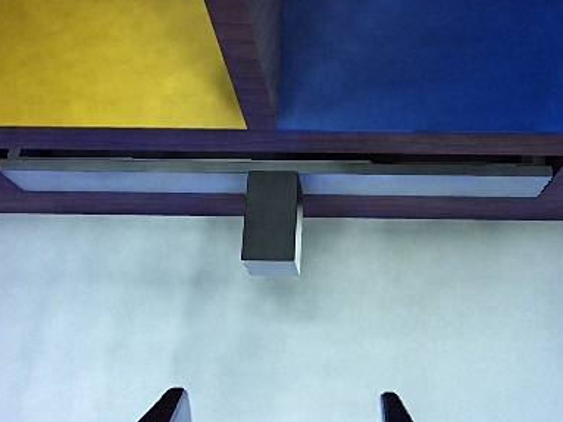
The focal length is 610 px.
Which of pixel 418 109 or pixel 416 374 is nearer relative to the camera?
pixel 418 109

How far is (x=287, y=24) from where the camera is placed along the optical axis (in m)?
0.133

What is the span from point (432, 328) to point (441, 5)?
8.2 centimetres

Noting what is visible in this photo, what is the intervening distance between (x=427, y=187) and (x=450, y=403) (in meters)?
0.056

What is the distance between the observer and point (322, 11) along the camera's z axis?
0.436ft

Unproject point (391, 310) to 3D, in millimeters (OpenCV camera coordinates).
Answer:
(30, 27, 163)

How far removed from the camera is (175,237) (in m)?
0.177

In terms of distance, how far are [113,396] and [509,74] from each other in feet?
0.410

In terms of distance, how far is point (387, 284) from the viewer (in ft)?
0.543

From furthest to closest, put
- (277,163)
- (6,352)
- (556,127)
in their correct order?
(6,352), (277,163), (556,127)

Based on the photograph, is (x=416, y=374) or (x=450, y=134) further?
(x=416, y=374)

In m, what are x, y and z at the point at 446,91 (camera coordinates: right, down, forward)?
(0.034, -0.025, 0.123)

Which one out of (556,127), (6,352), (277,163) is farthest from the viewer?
(6,352)

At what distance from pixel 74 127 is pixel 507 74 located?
90 millimetres

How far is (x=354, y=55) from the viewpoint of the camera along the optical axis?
128 mm

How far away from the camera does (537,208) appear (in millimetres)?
157

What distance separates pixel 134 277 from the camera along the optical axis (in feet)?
0.572

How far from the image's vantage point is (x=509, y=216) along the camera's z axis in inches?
6.48

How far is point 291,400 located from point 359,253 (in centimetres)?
4.3

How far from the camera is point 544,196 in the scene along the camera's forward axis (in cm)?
14.9

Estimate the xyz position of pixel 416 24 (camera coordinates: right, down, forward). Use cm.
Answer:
(2.9, -4.0, 13.0)

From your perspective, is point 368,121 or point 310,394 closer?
point 368,121

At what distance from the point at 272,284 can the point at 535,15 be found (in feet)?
0.311
